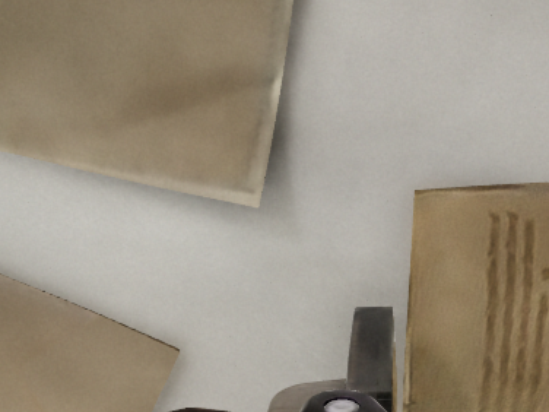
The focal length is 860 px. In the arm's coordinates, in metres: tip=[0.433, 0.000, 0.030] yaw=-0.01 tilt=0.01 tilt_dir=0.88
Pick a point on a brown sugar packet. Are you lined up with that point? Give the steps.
Brown sugar packet: pixel (476, 253)
Going straight down, the gripper lands at: (532, 324)
Gap right in the picture ≈ -0.012 m
Gap up in the picture ≈ 0.015 m
Picture right, in the arm's axes = (cos(yaw), sin(yaw)) = (cos(-0.01), sin(-0.01)) = (1.000, -0.010)
Picture up, in the arm's axes = (-sin(yaw), cos(yaw)) = (0.010, 1.000)
Move = gap right · picture right + gap up · picture up = -0.012 · (1.000, -0.010) + 0.015 · (0.010, 1.000) = (-0.012, 0.015) m
New position = tip + move = (0.433, 0.000) + (-0.012, 0.015) = (0.421, 0.015) m
Distance to move = √((-0.012)² + 0.015²) = 0.019 m
Lined up (within 0.02 m)? 0.019 < 0.02, so yes
